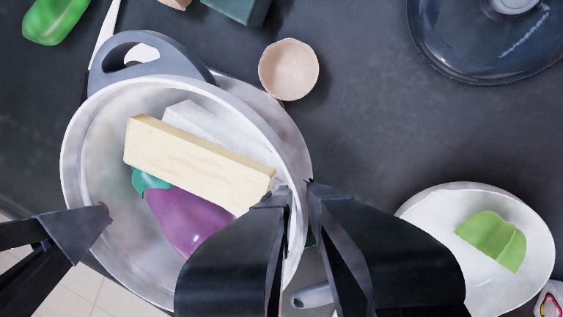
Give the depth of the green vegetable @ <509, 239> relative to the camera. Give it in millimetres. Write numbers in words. two hundred twenty-nine millimetres
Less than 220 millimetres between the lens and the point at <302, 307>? no
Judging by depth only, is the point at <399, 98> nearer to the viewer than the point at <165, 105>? no
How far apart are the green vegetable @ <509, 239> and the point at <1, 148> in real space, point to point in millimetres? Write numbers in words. four hundred eighty-six millimetres
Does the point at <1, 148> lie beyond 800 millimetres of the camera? no
